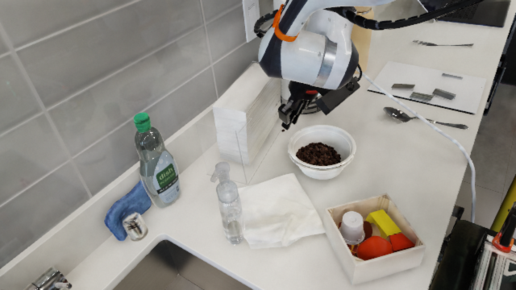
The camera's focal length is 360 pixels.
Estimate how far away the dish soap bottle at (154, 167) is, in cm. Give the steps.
Actual size ≈ 7.8 cm
Edge pixels: (139, 173), (175, 161)
Apparent size = √((175 − 139)² + (173 − 161)²) = 38 px
Distance from the camera = focal length × actual size / apparent size = 360 × 7.8 / 38 = 73.9 cm
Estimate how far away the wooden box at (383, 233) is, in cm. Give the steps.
Actual size ≈ 14.5 cm
Edge pixels: (333, 249), (411, 225)
Apparent size = √((411 − 333)² + (249 − 225)²) = 82 px
Distance from the camera = focal length × actual size / apparent size = 360 × 14.5 / 82 = 63.7 cm
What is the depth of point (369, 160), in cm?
88.2
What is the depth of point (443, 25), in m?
1.477
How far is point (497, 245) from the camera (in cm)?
66.8
